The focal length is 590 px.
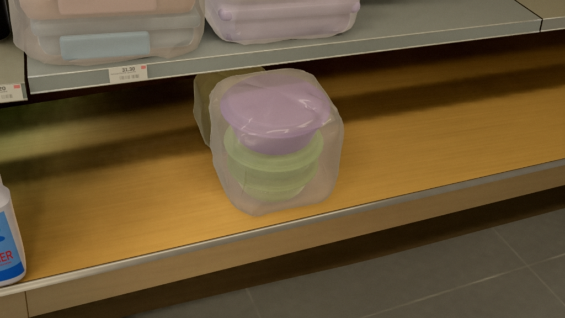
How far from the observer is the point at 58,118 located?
124.5cm

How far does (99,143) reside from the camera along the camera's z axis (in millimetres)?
1188

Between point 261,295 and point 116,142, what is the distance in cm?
41.9

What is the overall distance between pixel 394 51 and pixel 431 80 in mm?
157

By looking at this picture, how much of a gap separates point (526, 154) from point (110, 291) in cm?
87.9

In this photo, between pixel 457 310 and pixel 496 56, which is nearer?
pixel 457 310

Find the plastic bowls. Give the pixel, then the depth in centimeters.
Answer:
(280, 168), 97.1 centimeters

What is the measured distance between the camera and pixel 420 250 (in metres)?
1.28

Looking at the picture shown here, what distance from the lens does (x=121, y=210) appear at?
3.435 ft

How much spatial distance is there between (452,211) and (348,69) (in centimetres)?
48.8

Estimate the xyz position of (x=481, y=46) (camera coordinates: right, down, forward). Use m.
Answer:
(0.554, -0.314, 1.651)

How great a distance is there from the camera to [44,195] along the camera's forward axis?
1.06 metres

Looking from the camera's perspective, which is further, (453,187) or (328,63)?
(328,63)

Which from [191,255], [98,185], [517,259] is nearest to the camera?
[191,255]

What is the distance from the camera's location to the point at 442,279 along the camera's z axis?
4.006 feet

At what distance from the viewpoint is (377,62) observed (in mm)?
1520

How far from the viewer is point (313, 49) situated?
983mm

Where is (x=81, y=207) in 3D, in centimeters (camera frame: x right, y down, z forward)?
(-35.5, 8.5, 104.6)
